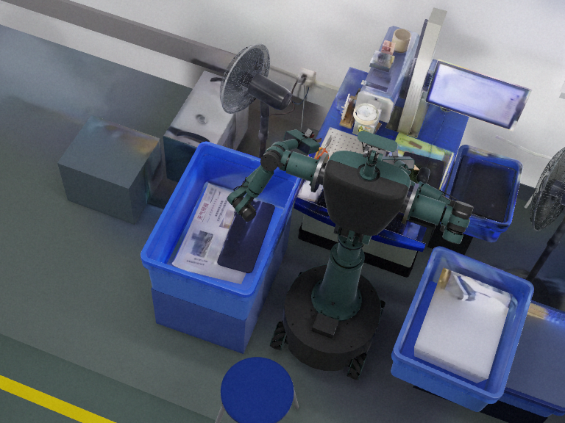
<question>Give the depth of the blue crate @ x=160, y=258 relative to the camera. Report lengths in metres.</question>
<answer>~3.75 m</answer>
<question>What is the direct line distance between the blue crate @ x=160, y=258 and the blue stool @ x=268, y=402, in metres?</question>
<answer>~0.86 m</answer>
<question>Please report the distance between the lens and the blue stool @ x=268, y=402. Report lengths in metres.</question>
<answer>~3.42 m</answer>
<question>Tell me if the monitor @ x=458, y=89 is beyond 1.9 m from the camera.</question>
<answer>yes</answer>
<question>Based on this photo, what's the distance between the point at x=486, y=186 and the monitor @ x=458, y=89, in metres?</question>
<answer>~0.59 m</answer>
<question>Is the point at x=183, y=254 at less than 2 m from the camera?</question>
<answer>no</answer>
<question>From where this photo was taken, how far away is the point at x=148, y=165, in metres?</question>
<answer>~4.28 m</answer>
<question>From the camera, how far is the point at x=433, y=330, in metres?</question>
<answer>~3.54 m</answer>
